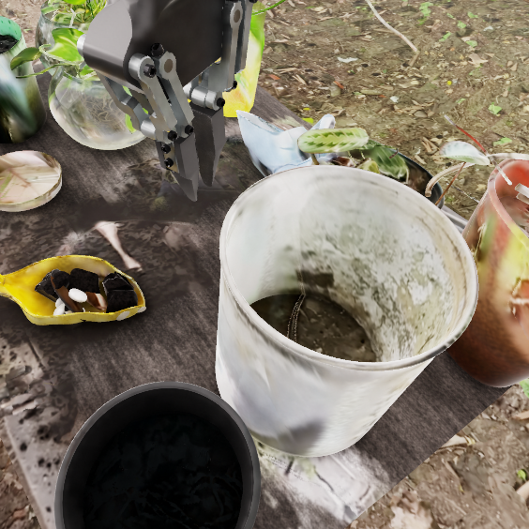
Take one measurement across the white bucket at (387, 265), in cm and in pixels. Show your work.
True span ≈ 17.4 cm
Opposite edges: (229, 210), (409, 384)
Span in pixels = √((409 - 229)² + (384 - 210)²) = 250 px
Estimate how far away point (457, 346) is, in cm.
47.8
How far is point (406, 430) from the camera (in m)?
0.429
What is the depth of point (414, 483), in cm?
103.9
